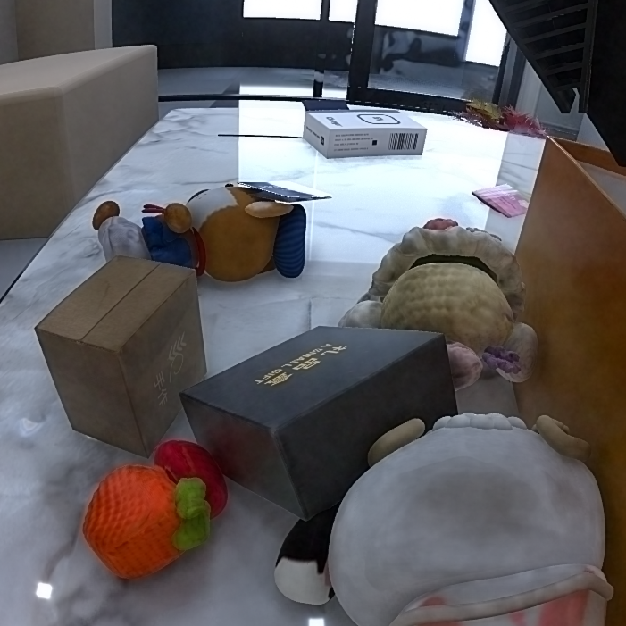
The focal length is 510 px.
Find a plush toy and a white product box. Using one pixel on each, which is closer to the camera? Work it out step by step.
Plush toy: pixel (431, 294), depth ~ 19.1 cm
White product box: pixel (379, 132), depth ~ 49.0 cm
Depths: 19.1 < 49.0
Answer: plush toy
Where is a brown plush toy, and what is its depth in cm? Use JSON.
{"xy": [240, 232], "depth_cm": 27.1}
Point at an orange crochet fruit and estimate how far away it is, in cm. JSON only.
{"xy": [156, 513], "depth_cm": 14.4}
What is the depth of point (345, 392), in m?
0.148
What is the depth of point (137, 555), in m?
0.141
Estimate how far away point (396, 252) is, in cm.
21.2
